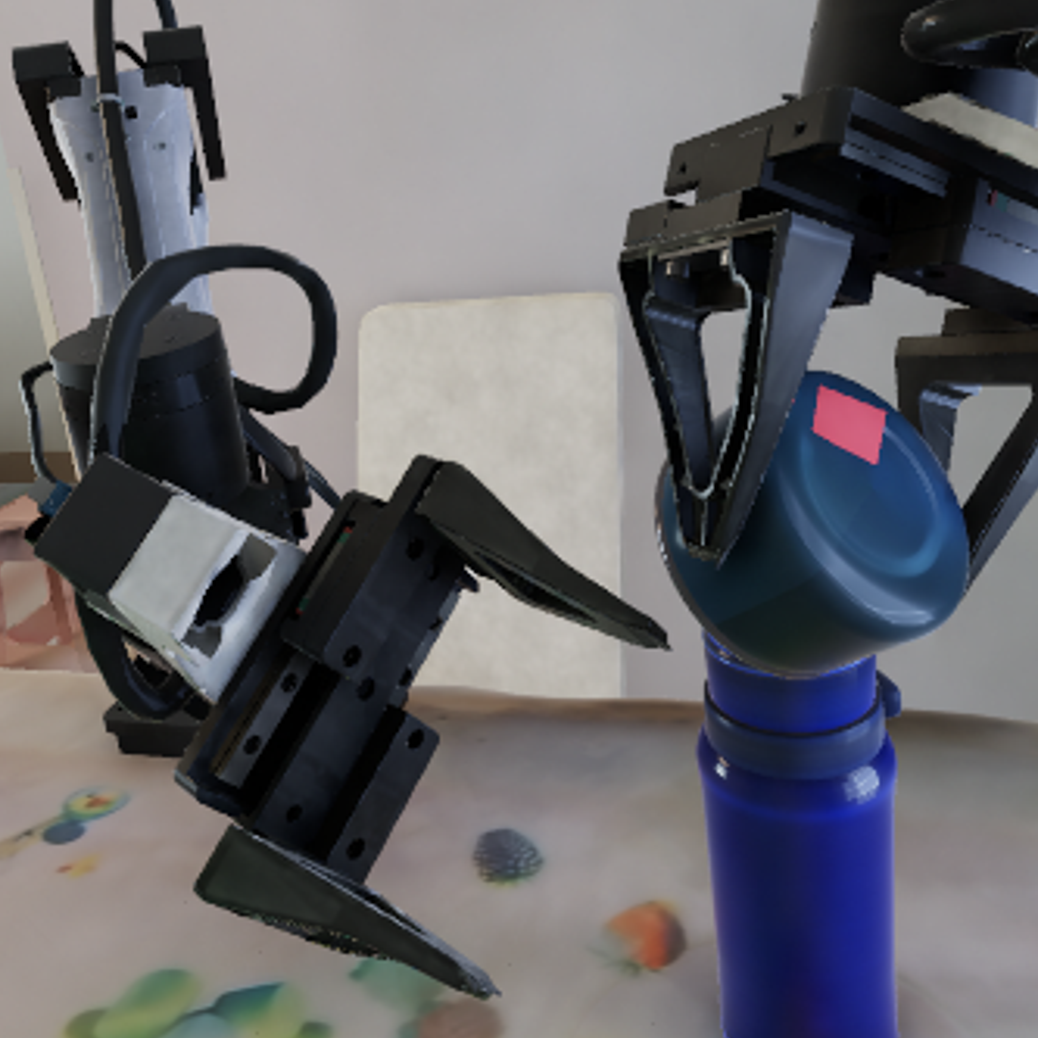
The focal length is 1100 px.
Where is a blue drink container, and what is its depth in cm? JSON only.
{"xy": [793, 812], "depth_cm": 39.6}
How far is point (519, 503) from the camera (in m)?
1.376
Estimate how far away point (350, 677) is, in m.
0.318
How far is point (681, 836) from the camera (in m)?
0.587
